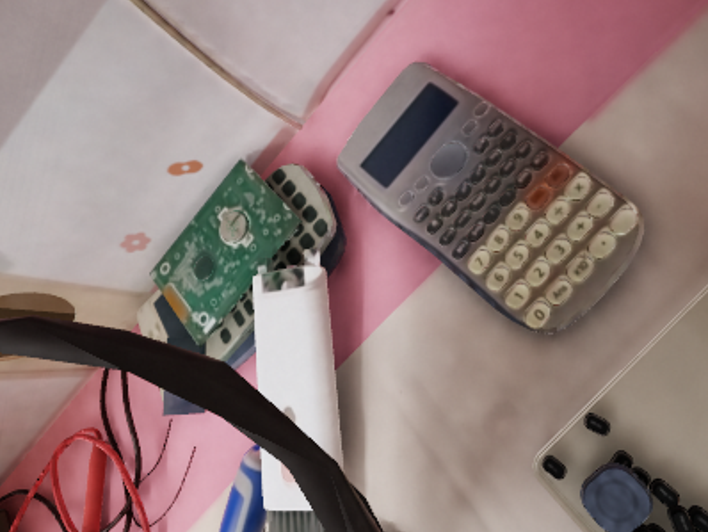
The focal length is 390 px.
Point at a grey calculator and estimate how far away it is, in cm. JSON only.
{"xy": [482, 216], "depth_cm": 18.5}
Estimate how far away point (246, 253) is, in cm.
22.7
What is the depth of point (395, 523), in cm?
17.7
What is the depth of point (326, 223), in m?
0.217
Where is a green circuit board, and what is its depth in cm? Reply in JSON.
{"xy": [201, 258], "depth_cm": 23.6}
